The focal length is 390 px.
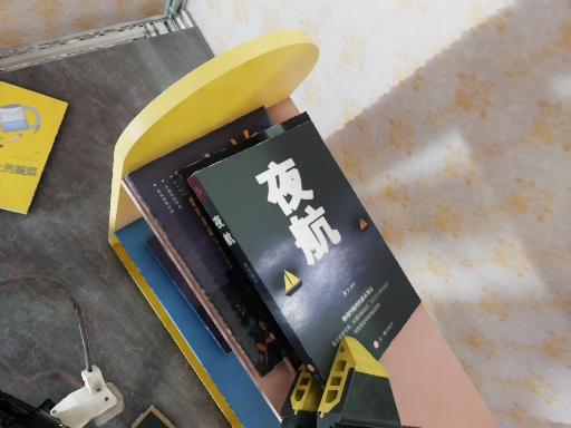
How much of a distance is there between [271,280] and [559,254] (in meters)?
0.378

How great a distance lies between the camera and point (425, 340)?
0.432 metres

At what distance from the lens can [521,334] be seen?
564mm

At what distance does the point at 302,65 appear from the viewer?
0.345 metres

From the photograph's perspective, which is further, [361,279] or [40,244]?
[40,244]

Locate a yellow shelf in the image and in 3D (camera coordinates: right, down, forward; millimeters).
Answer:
[240,391], at (-68, 269, 593)

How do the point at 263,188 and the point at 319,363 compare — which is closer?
the point at 319,363

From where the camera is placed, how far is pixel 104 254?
2.254 feet

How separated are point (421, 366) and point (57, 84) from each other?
2.463 feet

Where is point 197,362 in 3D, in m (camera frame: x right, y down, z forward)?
(-0.157, 0.266, 0.700)

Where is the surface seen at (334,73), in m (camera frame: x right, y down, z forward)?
(0.076, -0.222, 0.617)

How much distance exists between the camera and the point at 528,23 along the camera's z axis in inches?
15.19

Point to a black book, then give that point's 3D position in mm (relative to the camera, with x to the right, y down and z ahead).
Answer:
(296,182), at (9, -28, 343)

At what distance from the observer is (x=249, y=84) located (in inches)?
11.99

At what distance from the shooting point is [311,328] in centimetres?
30.3

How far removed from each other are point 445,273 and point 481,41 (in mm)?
349

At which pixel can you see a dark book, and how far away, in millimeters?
[242, 324], 336 millimeters

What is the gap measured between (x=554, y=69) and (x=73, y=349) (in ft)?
2.474

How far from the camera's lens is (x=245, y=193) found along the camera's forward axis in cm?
30.9

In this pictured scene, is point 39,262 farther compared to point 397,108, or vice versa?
point 39,262
